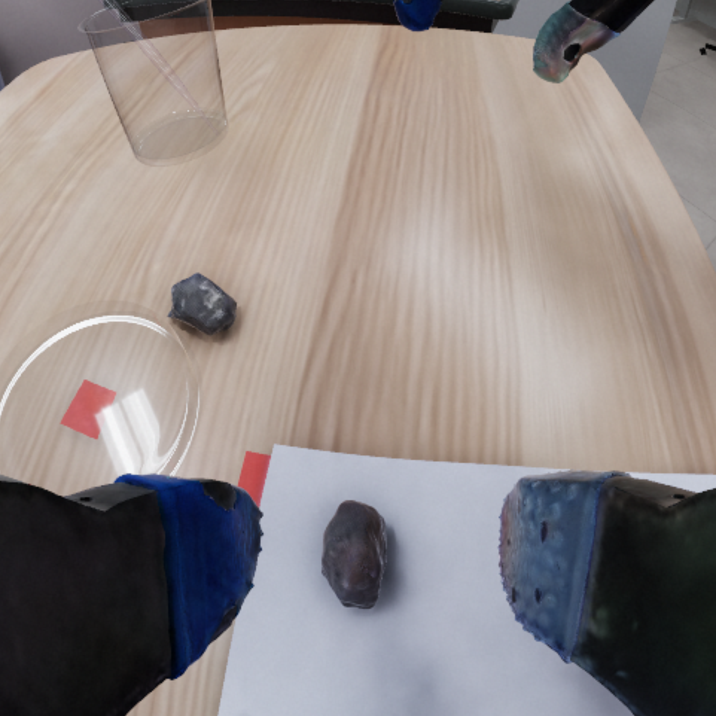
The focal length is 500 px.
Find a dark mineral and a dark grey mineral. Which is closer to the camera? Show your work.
Dark mineral: at (356, 539), depth ≈ 12.7 cm
Dark grey mineral: at (192, 305), depth ≈ 18.9 cm
Comparison: 12.7 < 18.9
Closer to the camera: dark mineral
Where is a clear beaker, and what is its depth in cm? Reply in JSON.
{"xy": [142, 76], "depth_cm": 21.5}
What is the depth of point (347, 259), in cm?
22.0
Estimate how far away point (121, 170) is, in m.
0.271
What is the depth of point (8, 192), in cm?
27.0
